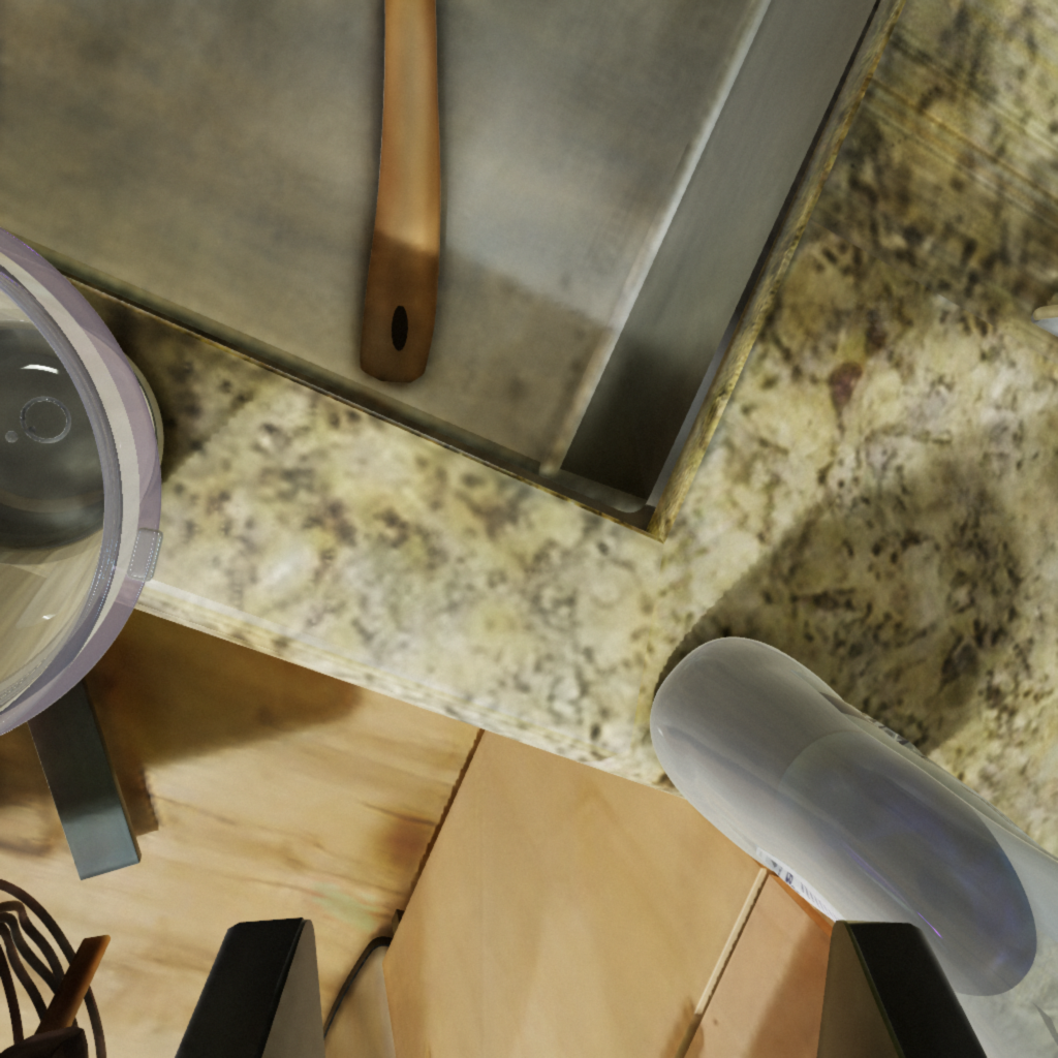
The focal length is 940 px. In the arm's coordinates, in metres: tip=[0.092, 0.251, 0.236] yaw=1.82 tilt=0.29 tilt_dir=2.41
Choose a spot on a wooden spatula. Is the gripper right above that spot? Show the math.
Wooden spatula: at (406, 236)
Going straight down, the gripper lands at: (365, 532)
Gap right in the image ≈ 0.031 m
Gap up in the image ≈ 0.119 m
Image right, in the arm's axes = (cos(yaw), sin(yaw)) = (cos(1.82), sin(1.82)) = (-0.247, 0.969)
Image up, in the arm's axes = (-sin(yaw), cos(yaw)) = (-0.969, -0.247)
Move = gap right × image right + gap up × image up = 0.031 × (-0.247, 0.969) + 0.119 × (-0.969, -0.247) = (-0.123, 0.001) m
New position = tip + move = (0.092, 0.251) + (-0.123, 0.001) = (-0.031, 0.252) m
Distance to move = √((-0.123)² + 0.001²) = 0.123 m
Lined up (within 0.02 m)? 0.123 ≥ 0.02, so no
